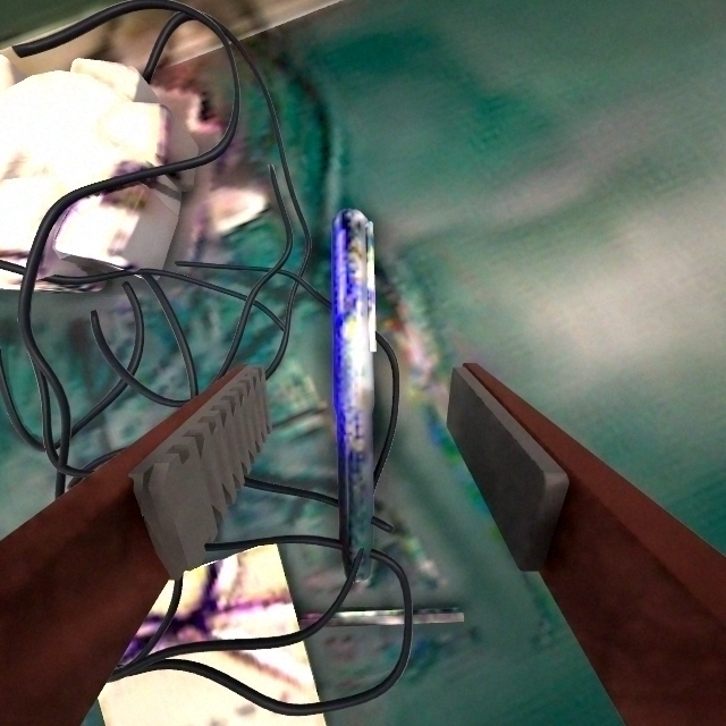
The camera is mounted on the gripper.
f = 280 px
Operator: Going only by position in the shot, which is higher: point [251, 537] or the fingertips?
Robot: the fingertips
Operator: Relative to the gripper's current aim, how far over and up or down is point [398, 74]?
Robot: 1.7 centimetres to the right, then 11.4 centimetres up
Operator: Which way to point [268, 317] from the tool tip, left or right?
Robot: left
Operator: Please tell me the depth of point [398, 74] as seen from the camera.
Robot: ~12.6 centimetres
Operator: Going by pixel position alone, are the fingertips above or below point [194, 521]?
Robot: above
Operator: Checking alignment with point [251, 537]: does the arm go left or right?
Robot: left
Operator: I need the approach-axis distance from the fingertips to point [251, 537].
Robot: ~1.0 centimetres
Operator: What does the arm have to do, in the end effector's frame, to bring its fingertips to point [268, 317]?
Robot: 3.8 centimetres to the left, then 1.3 centimetres up, then 4.7 centimetres forward
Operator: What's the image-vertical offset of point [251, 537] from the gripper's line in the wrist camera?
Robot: 6.5 centimetres down
